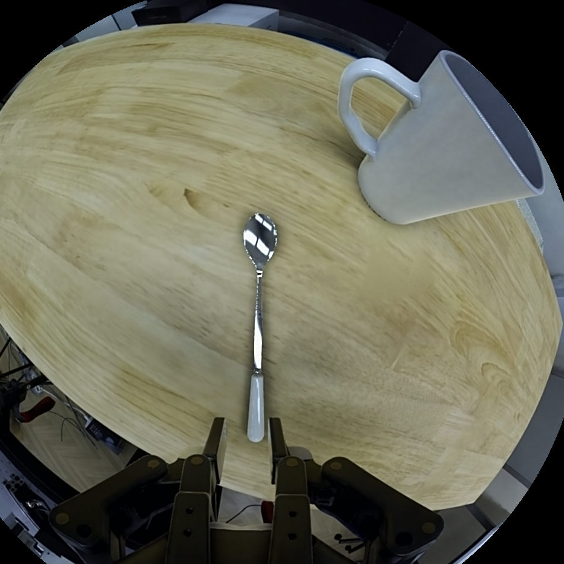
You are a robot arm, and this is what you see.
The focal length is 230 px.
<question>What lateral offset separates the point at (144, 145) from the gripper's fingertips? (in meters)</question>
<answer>0.094m left</answer>
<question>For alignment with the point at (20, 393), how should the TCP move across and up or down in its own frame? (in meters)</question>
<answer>0.380m left, then 0.072m down</answer>
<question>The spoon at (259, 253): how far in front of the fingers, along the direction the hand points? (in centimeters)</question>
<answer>4.4cm</answer>
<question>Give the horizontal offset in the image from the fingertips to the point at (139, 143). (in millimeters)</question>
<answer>101mm left</answer>
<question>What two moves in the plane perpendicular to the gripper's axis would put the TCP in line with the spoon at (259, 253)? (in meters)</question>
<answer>0.008m right, then 0.110m up</answer>
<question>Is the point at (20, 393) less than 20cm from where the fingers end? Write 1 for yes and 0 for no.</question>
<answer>0</answer>
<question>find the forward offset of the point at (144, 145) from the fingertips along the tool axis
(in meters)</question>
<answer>0.046m</answer>
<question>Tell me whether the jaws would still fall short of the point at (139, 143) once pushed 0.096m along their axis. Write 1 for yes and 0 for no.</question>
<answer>0</answer>
